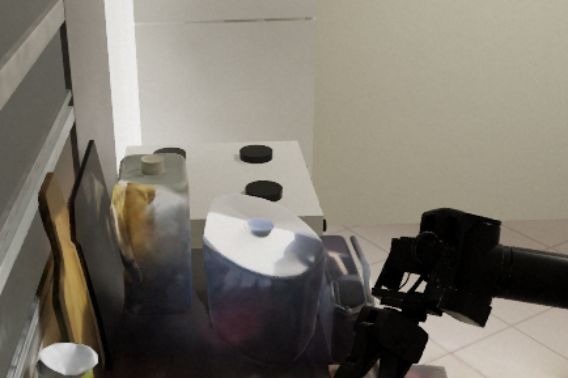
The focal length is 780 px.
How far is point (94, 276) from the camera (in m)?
1.37
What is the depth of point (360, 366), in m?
0.99
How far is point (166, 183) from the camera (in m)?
1.45
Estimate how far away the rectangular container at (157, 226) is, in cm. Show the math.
Physical span ≈ 32.3 cm
Edge pixels: (148, 154), (153, 315)
Apparent span = √((153 − 148)² + (315 − 154)²) = 161 px
Depth = focal length × physical span ÷ apparent span = 780 × 32.3 ÷ 161 = 156.5 cm
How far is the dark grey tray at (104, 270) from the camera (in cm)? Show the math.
Physical span ≈ 35.4 cm
Edge pixels: (80, 166), (116, 354)
Apparent span = √((116 − 80)² + (354 − 166)²) = 191 px
Depth = focal length × physical span ÷ apparent span = 780 × 35.4 ÷ 191 = 144.6 cm
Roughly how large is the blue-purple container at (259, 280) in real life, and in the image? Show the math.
Physical span ≈ 30.3 cm
Edge pixels: (247, 356), (271, 201)
Apparent span = √((271 − 247)² + (356 − 201)²) = 157 px
